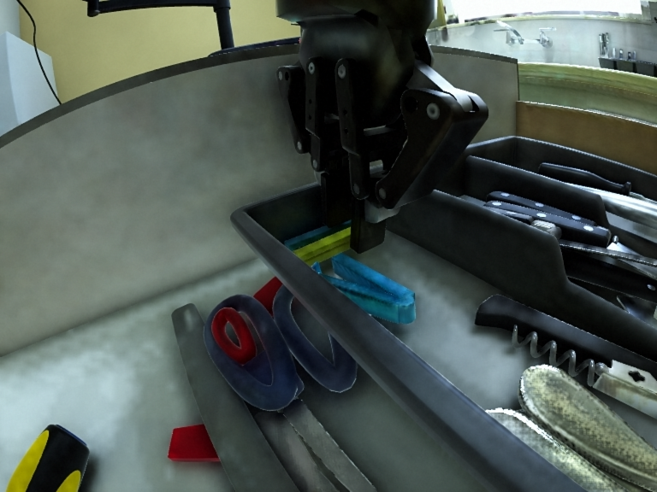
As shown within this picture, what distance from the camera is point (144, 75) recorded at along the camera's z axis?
0.147 metres

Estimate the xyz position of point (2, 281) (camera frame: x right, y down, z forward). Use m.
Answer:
(-0.243, 0.027, 0.133)

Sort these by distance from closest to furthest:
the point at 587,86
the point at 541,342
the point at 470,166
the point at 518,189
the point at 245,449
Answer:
the point at 245,449
the point at 541,342
the point at 518,189
the point at 470,166
the point at 587,86

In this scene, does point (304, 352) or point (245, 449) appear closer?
point (245, 449)

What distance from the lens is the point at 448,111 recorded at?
86 millimetres

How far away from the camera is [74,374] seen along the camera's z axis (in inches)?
5.22

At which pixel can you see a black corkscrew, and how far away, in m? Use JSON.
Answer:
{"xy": [634, 375], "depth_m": 0.069}

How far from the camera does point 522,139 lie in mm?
300

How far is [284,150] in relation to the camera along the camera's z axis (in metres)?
0.212

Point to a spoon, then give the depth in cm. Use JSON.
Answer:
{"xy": [542, 404], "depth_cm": 7.7}

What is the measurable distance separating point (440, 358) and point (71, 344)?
238 millimetres

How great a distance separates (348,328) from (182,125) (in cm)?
17.0

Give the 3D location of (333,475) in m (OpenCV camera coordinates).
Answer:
(0.002, 0.075, 0.080)

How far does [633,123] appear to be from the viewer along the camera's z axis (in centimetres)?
18.7

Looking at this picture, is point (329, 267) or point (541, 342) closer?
point (541, 342)

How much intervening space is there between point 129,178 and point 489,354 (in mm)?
224

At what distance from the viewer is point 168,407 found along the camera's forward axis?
0.116 meters

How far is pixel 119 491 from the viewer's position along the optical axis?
0.244 ft

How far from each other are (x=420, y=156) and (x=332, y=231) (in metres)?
0.105
